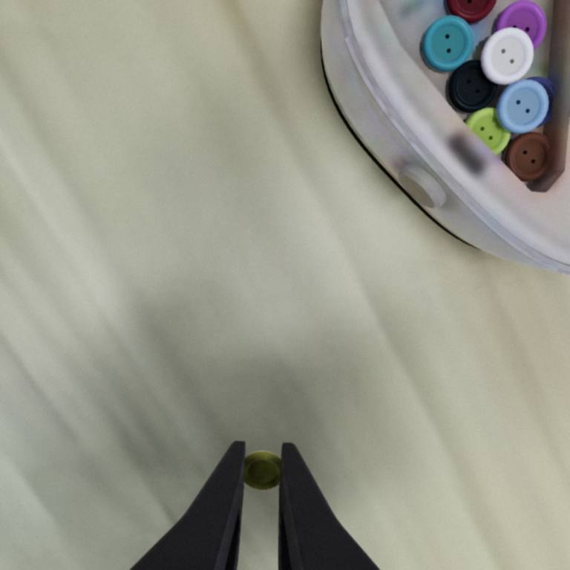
For this image, determine the depth of the light blue button @ (528, 111). Report lengths in meters.
About 0.089 m.
What's the 3D distance the black button @ (469, 75) to the light blue button @ (528, 111), in meters?
approx 0.016 m
what is distance of the white button @ (501, 54) to the camera
Report lengths in meters.
Roughly 0.086 m from the viewpoint.
Depth to the teal button @ (457, 38), please. Report lengths in meters.
0.088 m or so.
How long would a straight line from the white button @ (501, 54) to the teal button @ (457, 38) be, in meters?
Somewhere around 0.010 m.
